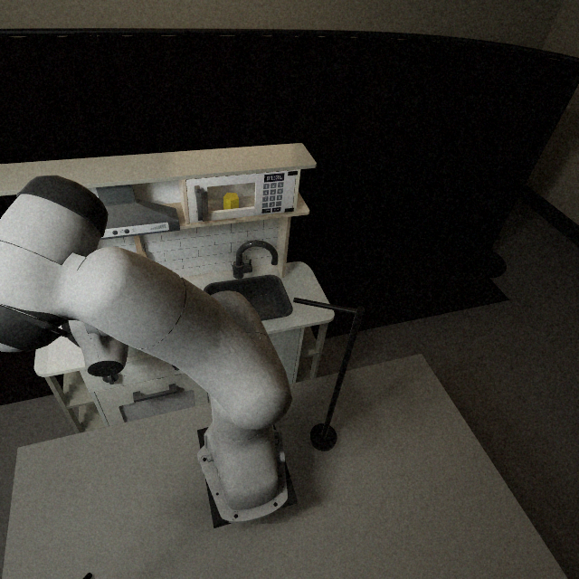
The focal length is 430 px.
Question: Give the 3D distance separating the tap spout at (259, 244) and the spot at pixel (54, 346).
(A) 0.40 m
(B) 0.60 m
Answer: (B) 0.60 m

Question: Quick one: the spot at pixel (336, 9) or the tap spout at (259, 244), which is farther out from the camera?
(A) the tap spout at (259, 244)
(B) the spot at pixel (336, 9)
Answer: (B) the spot at pixel (336, 9)

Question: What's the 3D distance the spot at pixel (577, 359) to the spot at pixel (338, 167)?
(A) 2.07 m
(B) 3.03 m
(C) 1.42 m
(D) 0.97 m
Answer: (C) 1.42 m

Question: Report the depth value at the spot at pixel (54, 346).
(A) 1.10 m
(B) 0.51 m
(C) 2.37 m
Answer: (A) 1.10 m

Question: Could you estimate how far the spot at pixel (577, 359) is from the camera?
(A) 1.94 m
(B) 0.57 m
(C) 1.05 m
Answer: (A) 1.94 m

